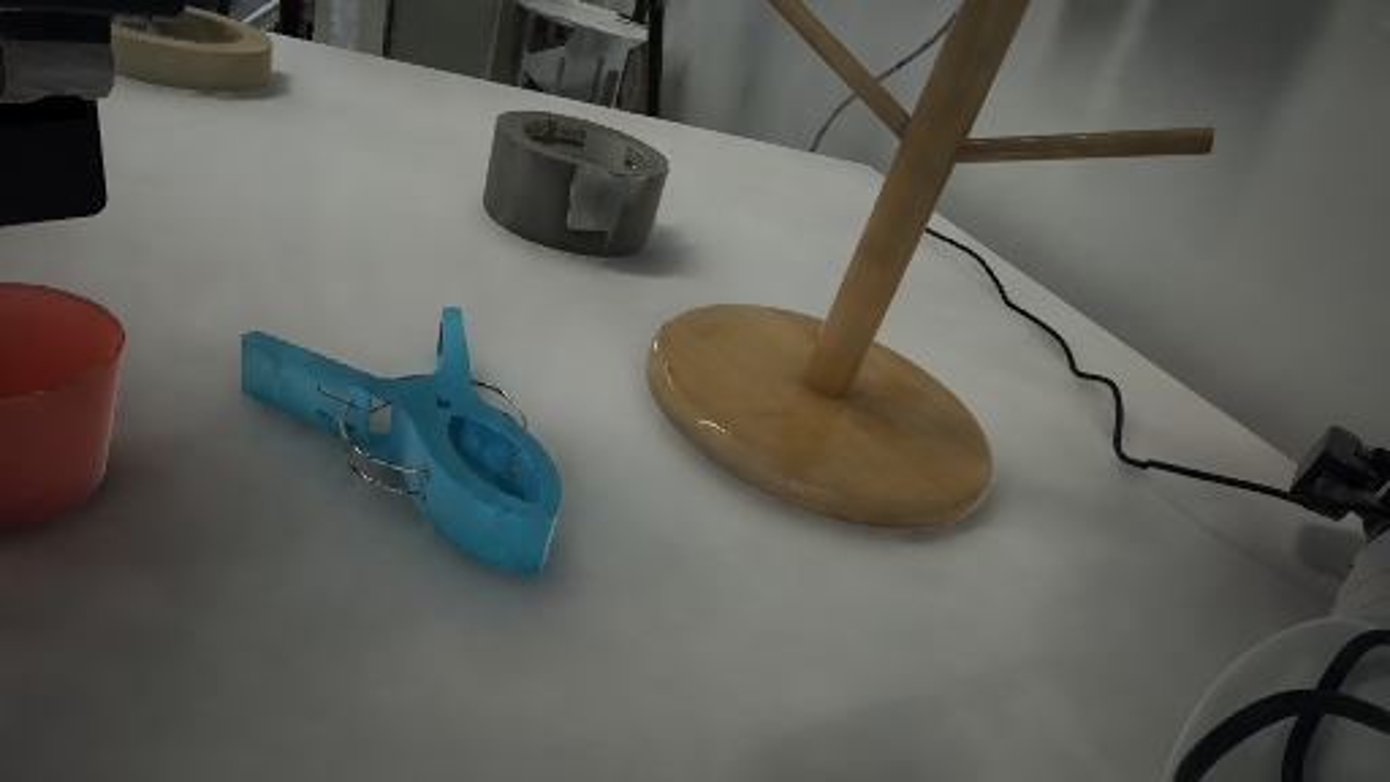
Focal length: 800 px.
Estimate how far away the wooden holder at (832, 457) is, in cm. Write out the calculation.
Real span ~ 18.6 cm
Edge pixels: (730, 472), (1012, 42)
Span in the image = sqrt((1012 - 730)**2 + (472 - 42)**2) = 514 px
Distance from the camera = focal length * real span / span in the image = 800 * 18.6 / 514 = 28.9 cm
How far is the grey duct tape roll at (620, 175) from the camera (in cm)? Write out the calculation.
Real span ~ 9.8 cm
Edge pixels: (488, 164), (659, 206)
Span in the image = sqrt((659 - 488)**2 + (206 - 164)**2) = 176 px
Distance from the camera = focal length * real span / span in the image = 800 * 9.8 / 176 = 44.5 cm
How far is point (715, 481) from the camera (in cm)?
30.3
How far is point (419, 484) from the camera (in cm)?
24.1
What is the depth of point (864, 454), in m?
0.32
